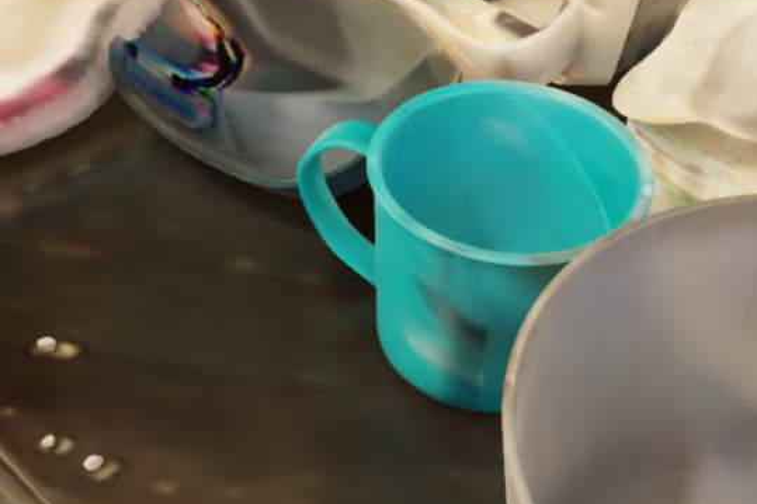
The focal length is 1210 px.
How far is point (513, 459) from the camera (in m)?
0.222
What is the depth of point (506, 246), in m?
0.385
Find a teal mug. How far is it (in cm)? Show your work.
Pixel: (458, 216)
Edge pixels: (376, 320), (546, 86)
Apparent size = √((546 − 376)² + (320 − 86)²) = 289 px
True size ≈ 8.2 cm
Depth = focal length × true size / apparent size = 1210 × 8.2 / 289 = 34.3 cm
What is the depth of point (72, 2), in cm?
41.8
